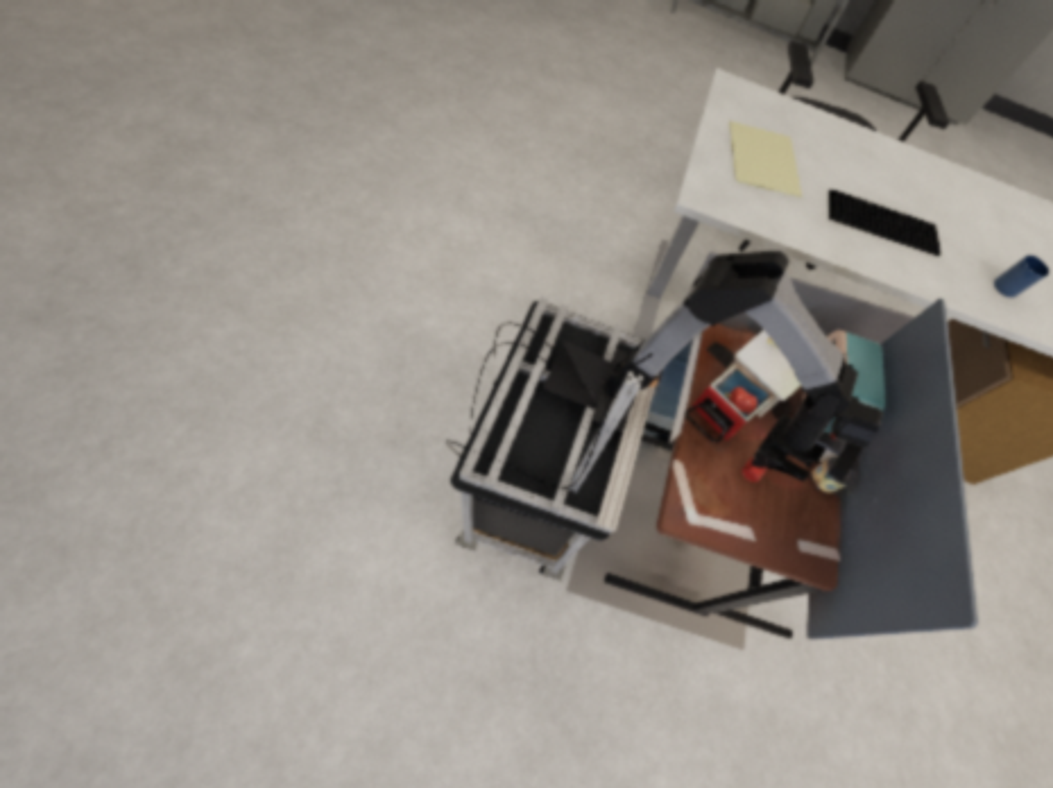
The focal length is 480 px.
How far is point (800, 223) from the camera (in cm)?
138.7
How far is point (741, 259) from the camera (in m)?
0.72
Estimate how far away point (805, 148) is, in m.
1.56
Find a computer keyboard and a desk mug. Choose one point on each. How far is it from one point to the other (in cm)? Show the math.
Computer keyboard: at (891, 229), depth ≈ 142.7 cm
Desk mug: at (1026, 268), depth ≈ 135.4 cm
Difference in the image plane ≈ 36.2 cm
Depth difference = 142.7 - 135.4 = 7.3 cm
Total distance = √(difference in the image plane² + depth difference²) = √(36.2² + 7.3²) = 36.9 cm
